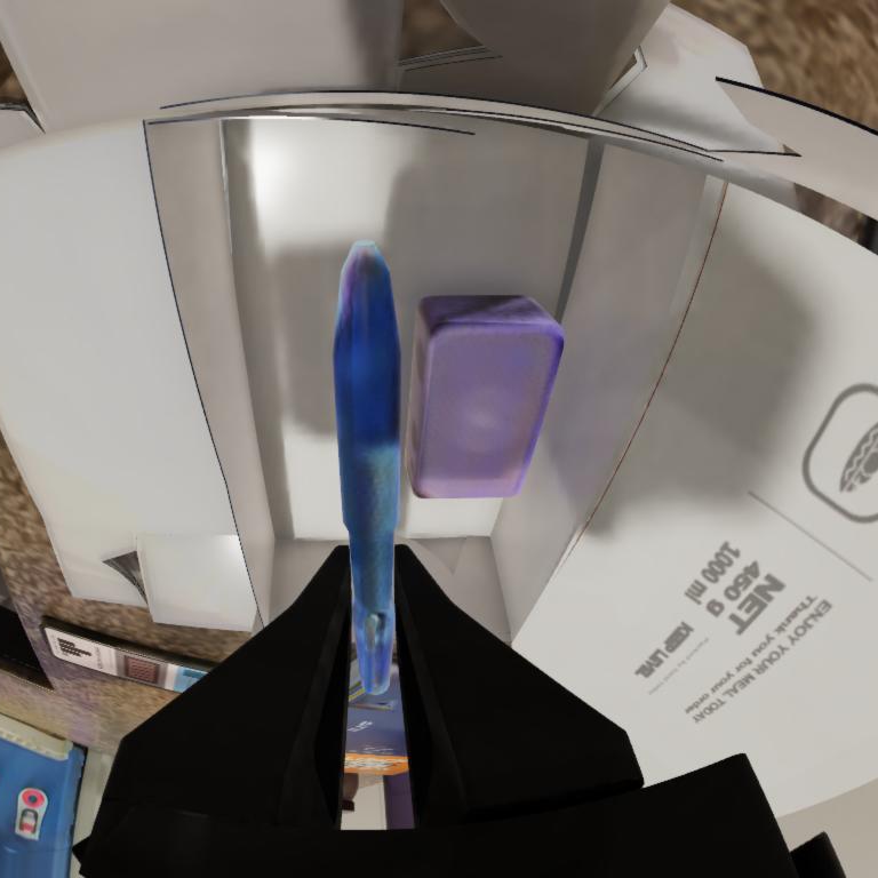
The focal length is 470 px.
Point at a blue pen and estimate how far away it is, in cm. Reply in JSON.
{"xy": [356, 329], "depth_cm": 6.8}
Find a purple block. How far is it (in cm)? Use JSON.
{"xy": [497, 368], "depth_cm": 13.4}
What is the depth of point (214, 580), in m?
0.22
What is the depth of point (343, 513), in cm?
9.5
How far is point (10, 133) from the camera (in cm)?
9.5
